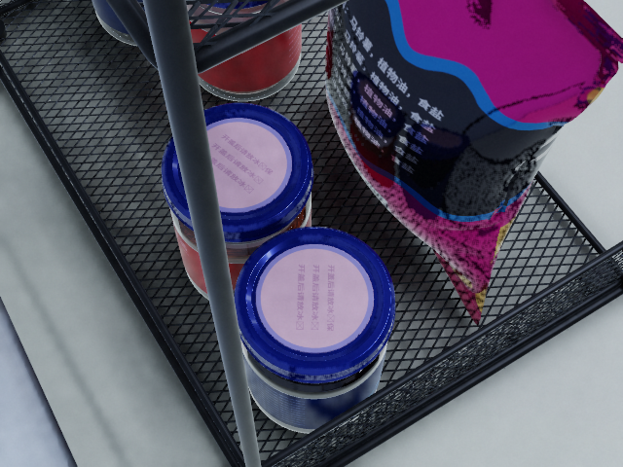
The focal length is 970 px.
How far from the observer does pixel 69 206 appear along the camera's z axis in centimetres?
46.2

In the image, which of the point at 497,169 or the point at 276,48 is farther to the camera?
the point at 276,48

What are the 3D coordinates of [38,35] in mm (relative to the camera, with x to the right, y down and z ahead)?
(-143, -104, 508)

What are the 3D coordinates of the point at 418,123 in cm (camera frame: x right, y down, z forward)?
(3.7, -3.9, 33.8)

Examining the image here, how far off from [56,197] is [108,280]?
0.052 metres

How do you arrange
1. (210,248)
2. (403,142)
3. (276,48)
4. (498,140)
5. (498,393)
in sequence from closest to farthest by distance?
(210,248)
(498,140)
(403,142)
(498,393)
(276,48)

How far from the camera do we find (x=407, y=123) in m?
0.342

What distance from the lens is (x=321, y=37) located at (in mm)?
503

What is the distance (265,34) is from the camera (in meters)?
0.138

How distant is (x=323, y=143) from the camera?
47.9cm

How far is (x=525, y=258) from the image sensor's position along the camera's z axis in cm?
44.7

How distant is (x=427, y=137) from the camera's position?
1.113 feet

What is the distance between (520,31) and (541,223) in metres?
0.171

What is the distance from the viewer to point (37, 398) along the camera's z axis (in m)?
0.417

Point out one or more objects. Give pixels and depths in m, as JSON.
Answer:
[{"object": "wire rack", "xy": [185, 109], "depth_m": 0.134}]

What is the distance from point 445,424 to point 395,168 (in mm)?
121

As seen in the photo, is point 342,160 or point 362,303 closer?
point 362,303

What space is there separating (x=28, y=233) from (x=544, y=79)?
0.857ft
